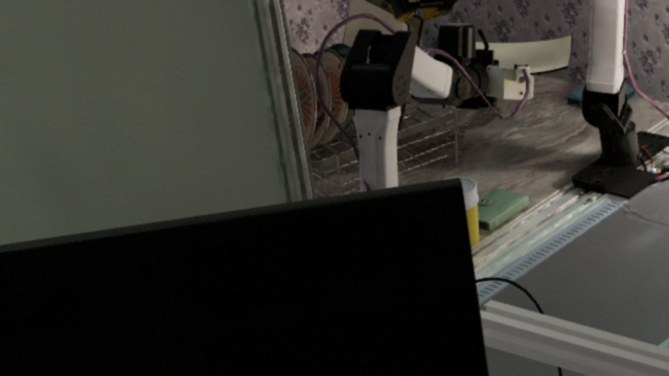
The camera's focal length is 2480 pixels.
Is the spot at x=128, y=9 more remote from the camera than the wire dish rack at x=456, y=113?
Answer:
No.
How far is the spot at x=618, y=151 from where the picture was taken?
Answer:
4.21 metres.
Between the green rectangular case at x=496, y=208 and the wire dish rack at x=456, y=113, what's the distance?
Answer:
0.22 metres.
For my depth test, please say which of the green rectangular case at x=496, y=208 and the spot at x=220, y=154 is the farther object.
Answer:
The green rectangular case at x=496, y=208.
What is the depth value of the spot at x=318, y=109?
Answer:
4.43 metres.
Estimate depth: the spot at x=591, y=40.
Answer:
4.14 metres.
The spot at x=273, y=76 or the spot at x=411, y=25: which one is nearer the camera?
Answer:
The spot at x=273, y=76.
